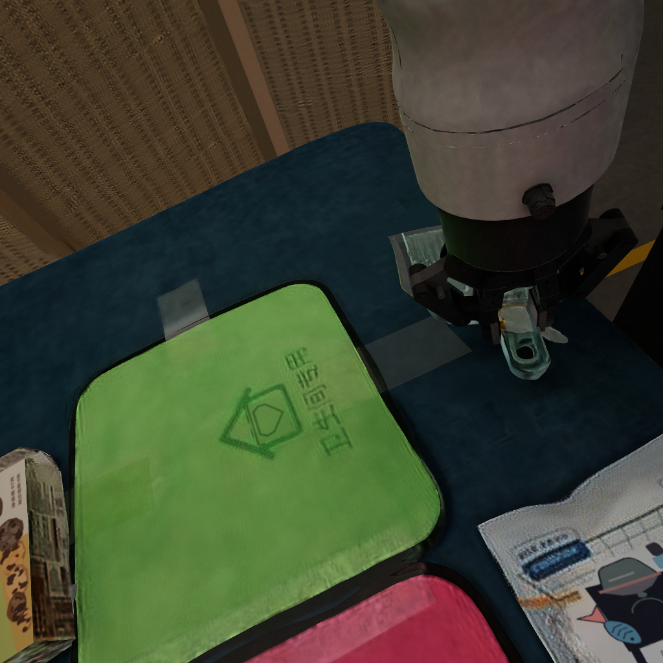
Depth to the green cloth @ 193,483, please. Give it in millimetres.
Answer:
359mm
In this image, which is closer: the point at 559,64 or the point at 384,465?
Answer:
The point at 559,64
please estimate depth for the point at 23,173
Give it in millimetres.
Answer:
767mm
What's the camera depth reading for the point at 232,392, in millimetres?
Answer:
402mm
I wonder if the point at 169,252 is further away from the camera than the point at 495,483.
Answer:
Yes
